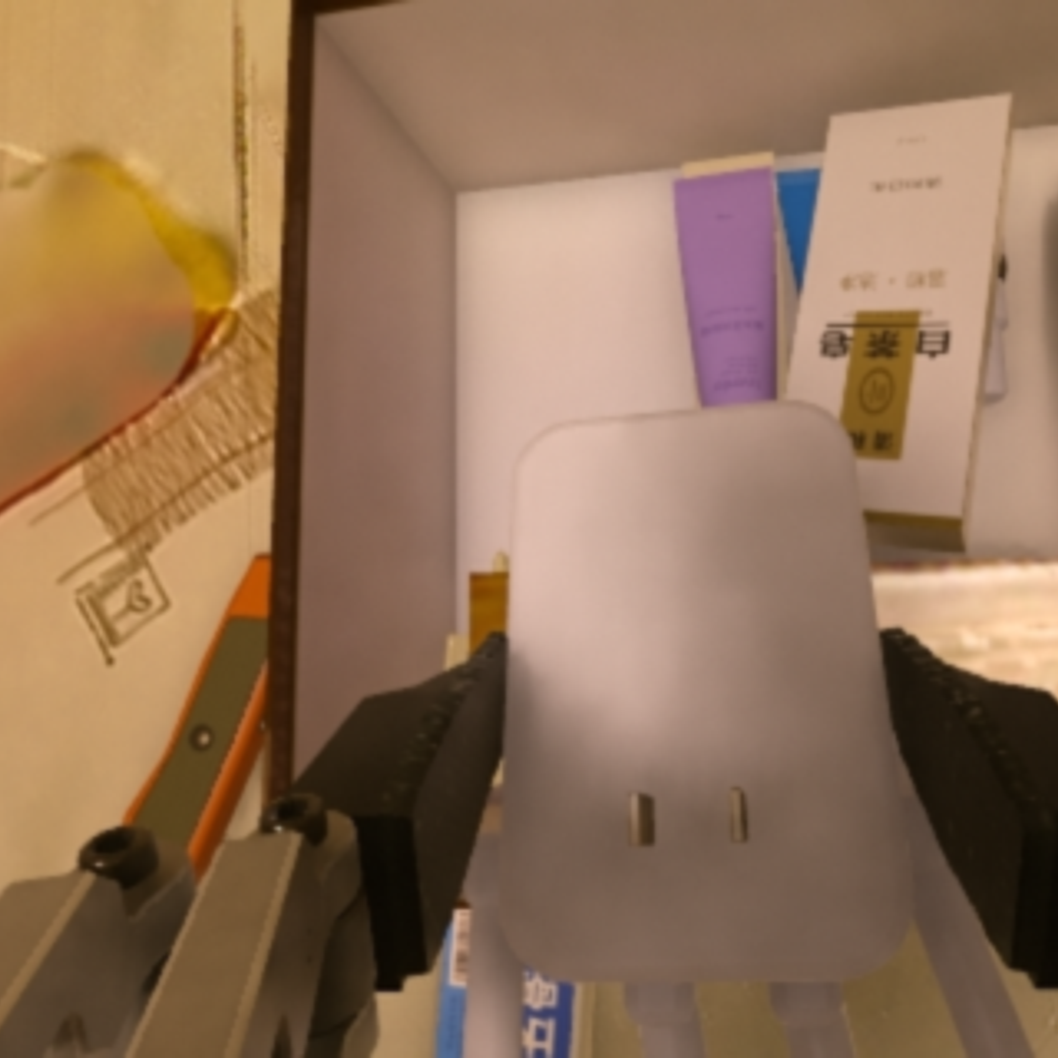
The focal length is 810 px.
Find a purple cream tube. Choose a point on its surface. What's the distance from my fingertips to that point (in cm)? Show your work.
Where the fingertips would meet: pixel (693, 656), depth: about 13.9 cm
Purple cream tube: pixel (732, 368), depth: about 26.2 cm
Forward = object depth - fingertip depth = 26.2 - 13.9 = 12.3 cm
Right of the fingertips: about 1.9 cm
Down from the fingertips: about -7.3 cm
Straight-line distance = sqrt(forward^2 + right^2 + down^2) = sqrt(12.3^2 + 1.9^2 + (-7.3)^2) = 14.4 cm
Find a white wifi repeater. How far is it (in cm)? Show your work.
Position in the image: (676, 735)
Edge pixels: (748, 403), (748, 981)
Size in pixels = 981 - 403 = 578 px
Actual size: about 8.2 cm
Depth = focal length * actual size / size in pixels = 810 * 8.2 / 578 = 11.5 cm
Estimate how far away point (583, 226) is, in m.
0.322
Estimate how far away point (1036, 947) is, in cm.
7.9
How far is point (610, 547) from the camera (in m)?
0.126
